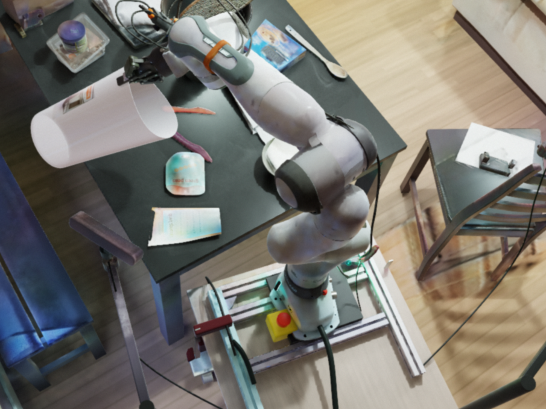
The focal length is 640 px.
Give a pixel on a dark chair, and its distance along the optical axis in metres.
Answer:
(501, 202), 2.106 metres

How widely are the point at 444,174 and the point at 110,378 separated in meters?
1.505

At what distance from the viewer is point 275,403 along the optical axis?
1.716 meters

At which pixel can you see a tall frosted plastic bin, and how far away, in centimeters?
(129, 109), 160.6 centimeters

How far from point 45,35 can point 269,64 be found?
77.8 centimetres

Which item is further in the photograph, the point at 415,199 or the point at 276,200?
the point at 415,199

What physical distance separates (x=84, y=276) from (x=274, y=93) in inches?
65.40

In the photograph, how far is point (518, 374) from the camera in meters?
2.593

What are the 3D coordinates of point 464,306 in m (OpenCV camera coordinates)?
(0.822, 0.441, 2.711)

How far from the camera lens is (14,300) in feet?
6.830

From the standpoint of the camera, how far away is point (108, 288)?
101.99 inches

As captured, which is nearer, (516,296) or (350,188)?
(350,188)

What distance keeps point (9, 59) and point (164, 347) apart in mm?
1606

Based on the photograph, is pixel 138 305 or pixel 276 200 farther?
pixel 138 305

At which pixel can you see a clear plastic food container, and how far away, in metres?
(94, 37), 2.144 metres

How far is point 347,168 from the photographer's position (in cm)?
120.7

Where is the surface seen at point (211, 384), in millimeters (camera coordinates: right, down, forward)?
(-237, 694, 2454)

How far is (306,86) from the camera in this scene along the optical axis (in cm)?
222.2

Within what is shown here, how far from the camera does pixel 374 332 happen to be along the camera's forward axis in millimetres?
1840

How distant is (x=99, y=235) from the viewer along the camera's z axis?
1.343m
